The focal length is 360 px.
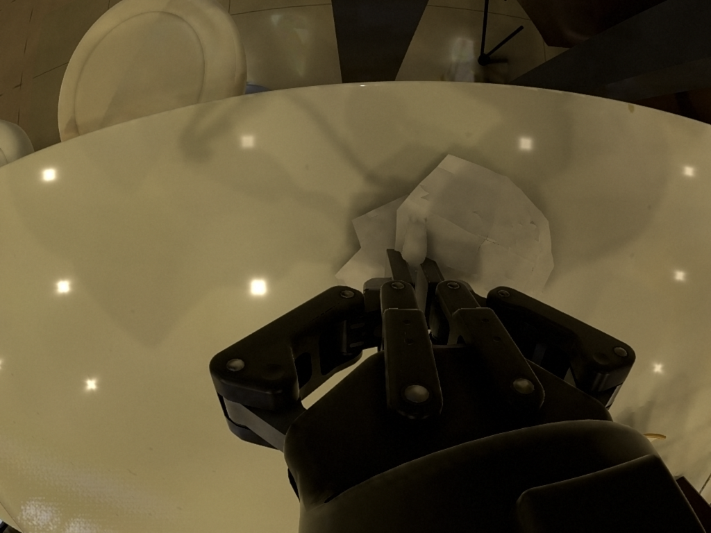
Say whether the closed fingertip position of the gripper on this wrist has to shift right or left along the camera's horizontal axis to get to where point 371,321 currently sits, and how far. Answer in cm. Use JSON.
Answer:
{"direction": "left", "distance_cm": 1.9}

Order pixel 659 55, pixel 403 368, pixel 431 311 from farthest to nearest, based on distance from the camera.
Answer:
1. pixel 659 55
2. pixel 431 311
3. pixel 403 368

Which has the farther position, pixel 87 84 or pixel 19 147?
pixel 19 147

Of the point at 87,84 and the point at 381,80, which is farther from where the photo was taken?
the point at 381,80

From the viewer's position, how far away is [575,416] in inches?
2.77

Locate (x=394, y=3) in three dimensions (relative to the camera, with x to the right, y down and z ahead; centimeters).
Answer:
(4.7, -31.3, 34.0)

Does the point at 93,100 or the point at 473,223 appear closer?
the point at 473,223

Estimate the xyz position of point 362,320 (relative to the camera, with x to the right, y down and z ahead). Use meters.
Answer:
(0.002, 0.018, 0.120)

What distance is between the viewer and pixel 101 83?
459 millimetres

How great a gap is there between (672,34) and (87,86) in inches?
38.37

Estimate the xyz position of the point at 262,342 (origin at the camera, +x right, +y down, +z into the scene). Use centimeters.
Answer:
(-2.6, 2.1, 9.5)

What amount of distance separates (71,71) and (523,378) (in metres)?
0.79

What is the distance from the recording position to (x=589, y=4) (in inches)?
26.77

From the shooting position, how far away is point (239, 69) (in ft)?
1.57

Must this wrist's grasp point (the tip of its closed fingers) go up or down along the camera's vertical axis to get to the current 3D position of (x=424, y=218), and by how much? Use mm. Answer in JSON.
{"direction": "up", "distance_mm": 22}

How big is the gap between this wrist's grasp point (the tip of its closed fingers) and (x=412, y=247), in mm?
25

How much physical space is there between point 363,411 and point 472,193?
11.2cm

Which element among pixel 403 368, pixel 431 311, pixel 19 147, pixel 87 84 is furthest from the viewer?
pixel 19 147

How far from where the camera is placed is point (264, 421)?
79mm

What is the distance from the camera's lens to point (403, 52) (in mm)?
512

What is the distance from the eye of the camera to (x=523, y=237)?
155mm

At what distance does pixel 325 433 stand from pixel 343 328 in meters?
0.05

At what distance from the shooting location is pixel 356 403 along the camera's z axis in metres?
0.08

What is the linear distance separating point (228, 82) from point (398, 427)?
55.2 cm

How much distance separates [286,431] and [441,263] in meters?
0.10

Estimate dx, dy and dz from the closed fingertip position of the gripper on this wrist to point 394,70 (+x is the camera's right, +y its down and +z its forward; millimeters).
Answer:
(51, -381, 443)

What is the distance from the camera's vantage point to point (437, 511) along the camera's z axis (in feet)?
0.11
